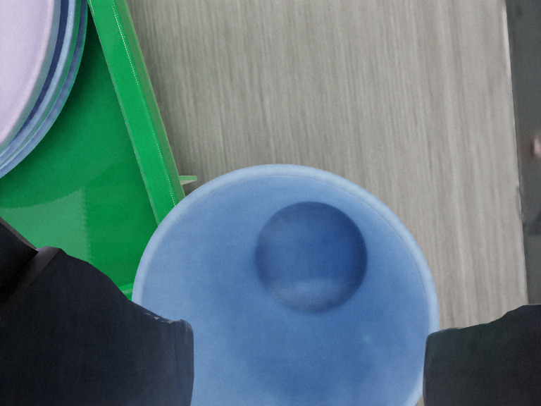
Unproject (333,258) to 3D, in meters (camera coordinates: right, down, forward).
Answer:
(0.032, 0.028, 0.280)

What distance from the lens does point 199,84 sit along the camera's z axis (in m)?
0.29

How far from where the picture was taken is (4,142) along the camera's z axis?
236 millimetres

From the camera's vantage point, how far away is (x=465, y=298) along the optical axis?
0.903 ft

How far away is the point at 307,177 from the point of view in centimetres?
15.5

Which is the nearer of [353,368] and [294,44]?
[353,368]

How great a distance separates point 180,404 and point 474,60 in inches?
9.56

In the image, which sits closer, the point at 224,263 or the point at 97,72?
the point at 224,263

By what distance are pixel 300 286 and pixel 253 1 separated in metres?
0.15

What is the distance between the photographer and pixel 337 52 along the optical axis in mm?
278

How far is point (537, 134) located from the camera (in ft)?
0.91

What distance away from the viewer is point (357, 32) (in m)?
0.28

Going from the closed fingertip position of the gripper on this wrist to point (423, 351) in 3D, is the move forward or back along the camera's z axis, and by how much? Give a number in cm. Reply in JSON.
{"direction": "forward", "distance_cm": 7.0}

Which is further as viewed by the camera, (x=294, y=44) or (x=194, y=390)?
(x=294, y=44)

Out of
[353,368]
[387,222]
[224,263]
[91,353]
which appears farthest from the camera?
[224,263]

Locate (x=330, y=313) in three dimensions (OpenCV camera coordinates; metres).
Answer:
(0.029, 0.054, 0.273)

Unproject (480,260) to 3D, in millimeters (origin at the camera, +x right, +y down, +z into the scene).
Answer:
(102, 28, 273)

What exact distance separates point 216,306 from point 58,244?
0.401 ft

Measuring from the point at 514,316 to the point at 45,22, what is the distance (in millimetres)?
225

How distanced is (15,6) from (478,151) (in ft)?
0.76

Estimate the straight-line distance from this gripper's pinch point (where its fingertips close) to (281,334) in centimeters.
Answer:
16.8

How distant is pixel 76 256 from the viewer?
29.8 centimetres

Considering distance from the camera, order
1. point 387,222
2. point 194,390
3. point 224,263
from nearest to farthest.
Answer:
1. point 387,222
2. point 194,390
3. point 224,263

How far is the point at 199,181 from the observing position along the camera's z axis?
0.29 m

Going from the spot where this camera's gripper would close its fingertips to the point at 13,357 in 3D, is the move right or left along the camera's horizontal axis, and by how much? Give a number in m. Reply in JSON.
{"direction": "left", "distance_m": 0.019}

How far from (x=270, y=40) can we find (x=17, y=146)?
131mm

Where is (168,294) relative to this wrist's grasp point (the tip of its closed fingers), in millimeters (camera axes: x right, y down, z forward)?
(-41, 13, 97)
